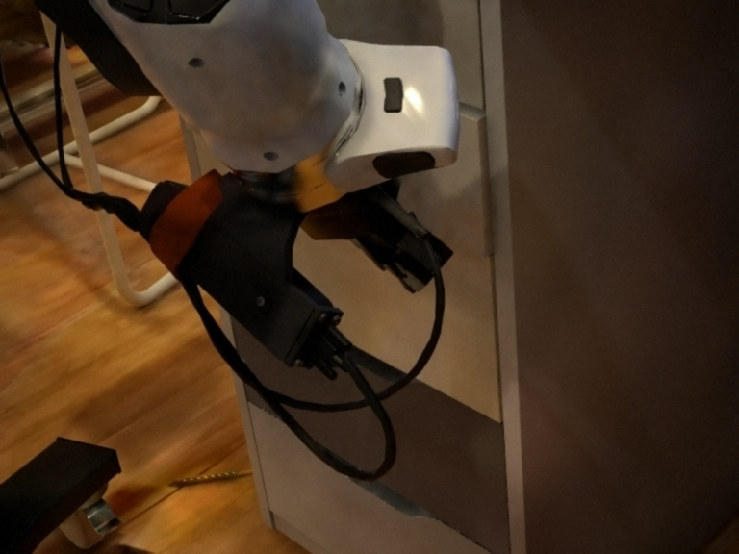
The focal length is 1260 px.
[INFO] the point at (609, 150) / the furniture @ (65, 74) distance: 0.81 metres.
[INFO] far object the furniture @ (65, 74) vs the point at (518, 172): The furniture @ (65, 74).
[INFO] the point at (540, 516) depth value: 0.96 metres.
